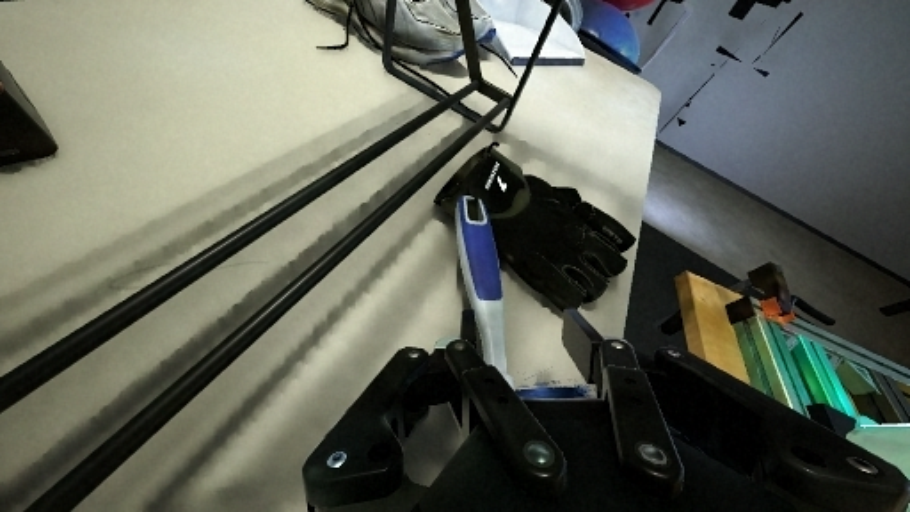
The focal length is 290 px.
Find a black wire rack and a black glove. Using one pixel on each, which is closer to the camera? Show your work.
Black wire rack: at (199, 374), depth ≈ 11.1 cm
Black glove: at (530, 217), depth ≈ 25.3 cm
Compare the depths: 11.1 < 25.3
Closer: black wire rack
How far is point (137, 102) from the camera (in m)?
0.236
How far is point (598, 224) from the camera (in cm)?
26.1
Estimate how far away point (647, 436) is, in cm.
7.2
